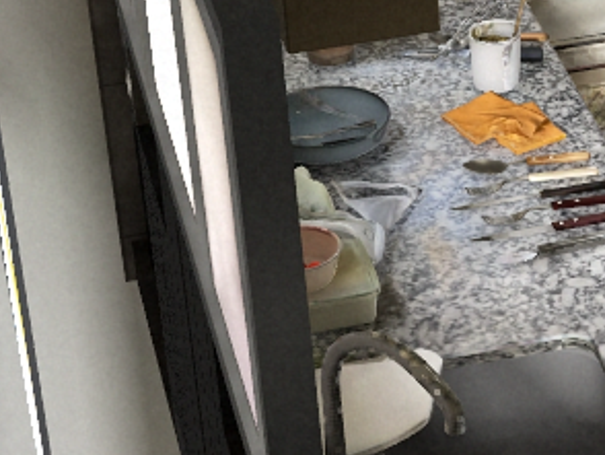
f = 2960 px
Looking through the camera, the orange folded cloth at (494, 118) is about four hundred eighteen centimetres away.
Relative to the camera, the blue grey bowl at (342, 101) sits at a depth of four hundred twenty-five centimetres.
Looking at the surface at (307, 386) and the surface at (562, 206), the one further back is the surface at (562, 206).
